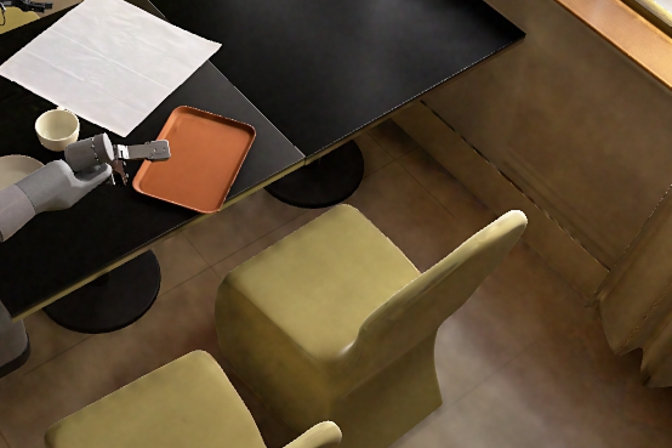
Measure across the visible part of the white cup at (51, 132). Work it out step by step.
True span ~ 10.5 cm
Edges: (38, 139), (77, 120)
Span in pixels = sqrt((77 - 38)**2 + (139 - 120)**2) = 43 px
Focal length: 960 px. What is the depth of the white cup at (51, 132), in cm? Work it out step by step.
Depth = focal length * true span / span in pixels = 960 * 10.5 / 43 = 234.4 cm
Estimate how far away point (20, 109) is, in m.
2.406
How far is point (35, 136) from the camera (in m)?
2.355
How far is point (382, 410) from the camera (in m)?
2.609
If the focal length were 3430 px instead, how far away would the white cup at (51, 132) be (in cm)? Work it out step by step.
Depth = focal length * true span / span in pixels = 3430 * 10.5 / 43 = 837.6 cm
